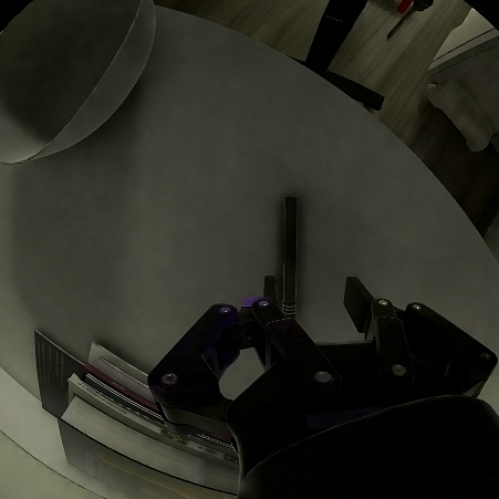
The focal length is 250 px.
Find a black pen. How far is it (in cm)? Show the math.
Pixel: (292, 232)
Opposite edges: (289, 304), (291, 195)
Apparent span = sqrt((291 - 289)**2 + (304 - 195)**2) = 109 px
Actual span ~ 8.3 cm
Distance = focal length * actual span / apparent span = 250 * 8.3 / 109 = 19.0 cm
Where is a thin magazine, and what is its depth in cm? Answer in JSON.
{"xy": [209, 445], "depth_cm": 23.5}
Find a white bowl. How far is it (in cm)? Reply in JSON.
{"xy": [65, 102], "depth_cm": 12.8}
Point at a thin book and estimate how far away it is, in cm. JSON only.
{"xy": [91, 394], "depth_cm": 19.9}
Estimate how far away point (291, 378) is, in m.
0.08
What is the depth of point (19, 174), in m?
0.15
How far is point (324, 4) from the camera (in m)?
0.63
